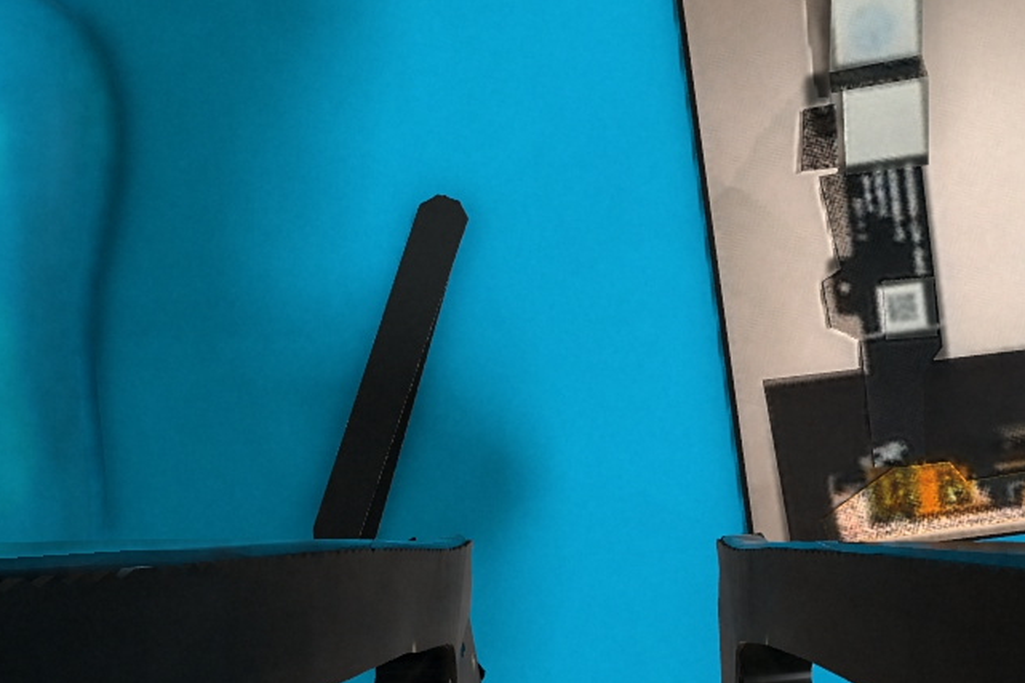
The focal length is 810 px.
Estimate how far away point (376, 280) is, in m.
0.151
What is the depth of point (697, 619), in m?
0.153
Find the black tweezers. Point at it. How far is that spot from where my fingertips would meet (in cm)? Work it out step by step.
Where the fingertips would meet: pixel (594, 599), depth ~ 8.8 cm
Black tweezers: pixel (389, 411), depth ~ 14.9 cm
Forward = object depth - fingertip depth = 14.9 - 8.8 = 6.1 cm
Right of the fingertips ~ -3.8 cm
Down from the fingertips ~ -1.1 cm
Total distance = sqrt(forward**2 + right**2 + down**2) = sqrt(6.1**2 + (-3.8)**2 + (-1.1)**2) = 7.3 cm
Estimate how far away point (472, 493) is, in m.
0.153
